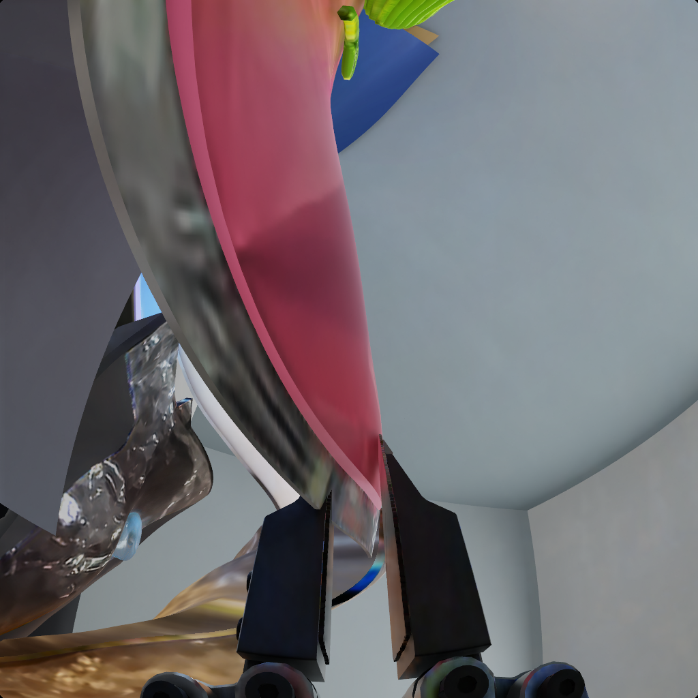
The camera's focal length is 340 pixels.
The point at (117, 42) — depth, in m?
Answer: about 0.011 m
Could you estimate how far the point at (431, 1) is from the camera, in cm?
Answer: about 8.7 cm
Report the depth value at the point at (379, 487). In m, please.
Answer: about 0.087 m
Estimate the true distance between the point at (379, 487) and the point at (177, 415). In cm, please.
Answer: about 21.2 cm
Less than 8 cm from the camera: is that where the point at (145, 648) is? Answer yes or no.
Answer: no
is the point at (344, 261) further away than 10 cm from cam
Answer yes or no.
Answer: no
